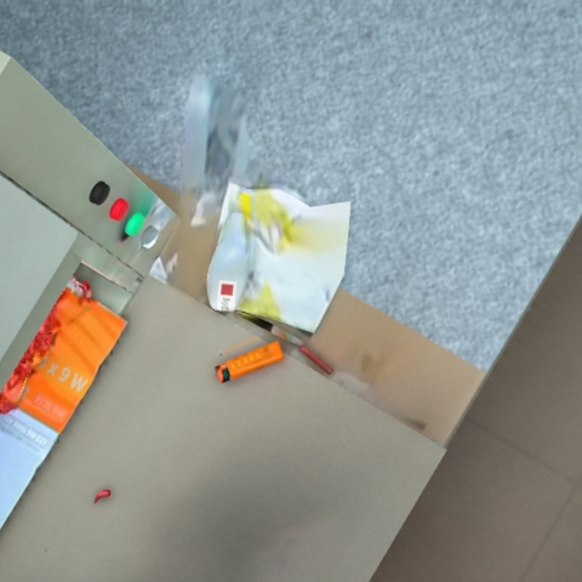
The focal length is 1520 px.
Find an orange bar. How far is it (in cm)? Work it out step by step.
Pixel: (262, 359)
Opposite edges: (217, 376), (281, 349)
Size in the image = sqrt((281 - 217)^2 + (376 - 349)^2) = 69 px
Real size: about 8.3 cm
Depth = focal length * real size / size in the image = 1520 * 8.3 / 69 = 182.8 cm
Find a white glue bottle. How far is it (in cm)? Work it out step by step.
Pixel: (226, 275)
Opposite edges: (222, 310), (236, 211)
Size in the image = sqrt((236 - 222)^2 + (310 - 211)^2) = 100 px
Real size: about 12.3 cm
Depth = focal length * real size / size in the image = 1520 * 12.3 / 100 = 187.0 cm
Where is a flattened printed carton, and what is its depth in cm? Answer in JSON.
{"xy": [49, 395], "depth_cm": 184.9}
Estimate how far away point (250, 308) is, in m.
1.850
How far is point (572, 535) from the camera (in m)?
2.435
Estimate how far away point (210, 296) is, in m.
1.835
